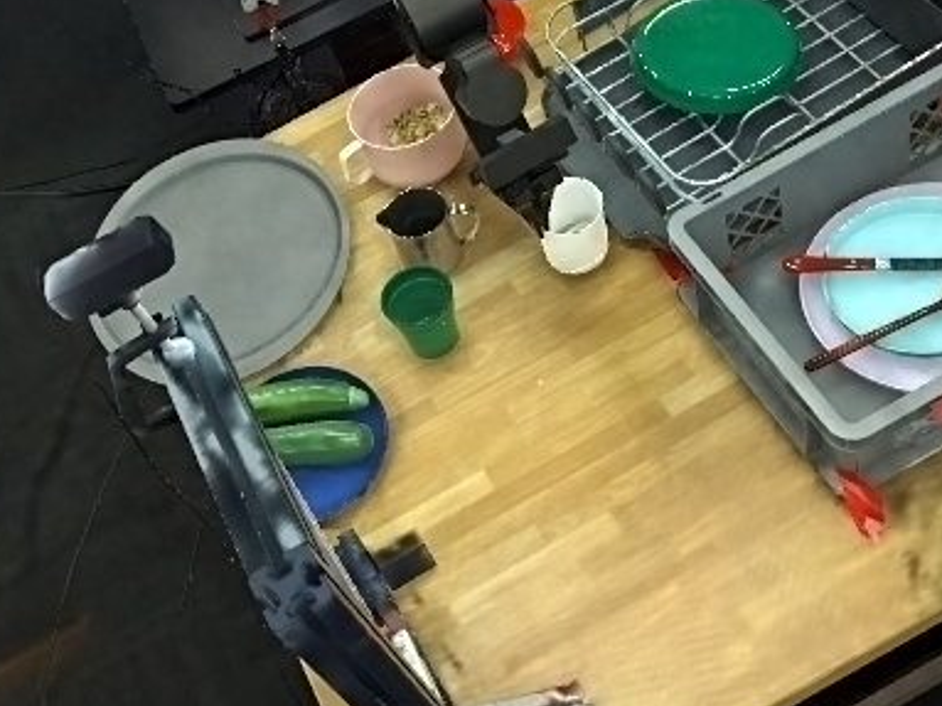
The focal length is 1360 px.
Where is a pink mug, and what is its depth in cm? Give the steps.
Location: (424, 163)
Edge pixels: (398, 186), (410, 64)
Size in the image = sqrt((410 - 398)^2 + (186 - 64)^2) = 123 px
Actual size ≈ 14.6 cm
Distance = focal length * actual size / size in the image = 1360 * 14.6 / 123 = 161.4 cm
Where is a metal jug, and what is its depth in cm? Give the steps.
Location: (409, 220)
Edge pixels: (378, 213), (464, 248)
Size in the image = sqrt((464 - 378)^2 + (248 - 213)^2) = 93 px
Actual size ≈ 10.3 cm
Distance = focal length * actual size / size in the image = 1360 * 10.3 / 93 = 150.6 cm
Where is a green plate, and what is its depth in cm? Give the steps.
Location: (702, 33)
Edge pixels: (629, 52), (804, 52)
Size in the image = 804 - 629 = 175 px
Actual size ≈ 18.3 cm
Distance = focal length * actual size / size in the image = 1360 * 18.3 / 175 = 142.2 cm
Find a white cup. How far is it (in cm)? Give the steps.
Location: (571, 198)
Edge pixels: (574, 177), (574, 273)
Size in the image = 273 - 177 = 96 px
Actual size ≈ 10.0 cm
Distance = focal length * actual size / size in the image = 1360 * 10.0 / 96 = 141.7 cm
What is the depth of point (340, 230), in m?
1.556
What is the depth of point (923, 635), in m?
1.728
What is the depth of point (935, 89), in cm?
132.6
